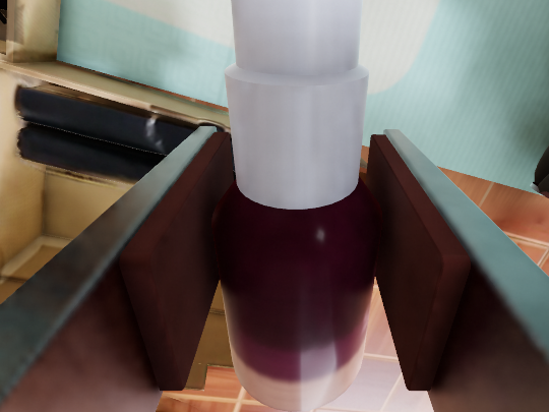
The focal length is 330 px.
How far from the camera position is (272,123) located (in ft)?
0.133

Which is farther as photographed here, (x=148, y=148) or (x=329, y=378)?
(x=148, y=148)

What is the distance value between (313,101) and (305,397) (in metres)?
0.056

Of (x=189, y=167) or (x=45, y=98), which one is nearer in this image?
(x=189, y=167)

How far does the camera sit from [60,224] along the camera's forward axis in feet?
1.016

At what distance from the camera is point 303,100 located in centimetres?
3.8

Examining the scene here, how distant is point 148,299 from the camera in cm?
3.8

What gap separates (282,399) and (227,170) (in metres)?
0.047

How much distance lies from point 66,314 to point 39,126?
11.00 inches

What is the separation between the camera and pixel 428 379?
0.042 m

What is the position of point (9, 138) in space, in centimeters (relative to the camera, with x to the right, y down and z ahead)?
(-17.3, -4.6, 23.3)

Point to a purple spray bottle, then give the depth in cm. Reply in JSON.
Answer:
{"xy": [276, 275], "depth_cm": 4.8}

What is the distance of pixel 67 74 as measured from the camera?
0.728 ft

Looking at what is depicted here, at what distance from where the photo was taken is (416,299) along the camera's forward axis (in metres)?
0.040

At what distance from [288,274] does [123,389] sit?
0.023 meters

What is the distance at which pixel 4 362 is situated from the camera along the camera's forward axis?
2.5cm

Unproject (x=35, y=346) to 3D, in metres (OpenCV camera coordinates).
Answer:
(-0.017, 0.010, 0.026)

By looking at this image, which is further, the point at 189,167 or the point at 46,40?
the point at 46,40
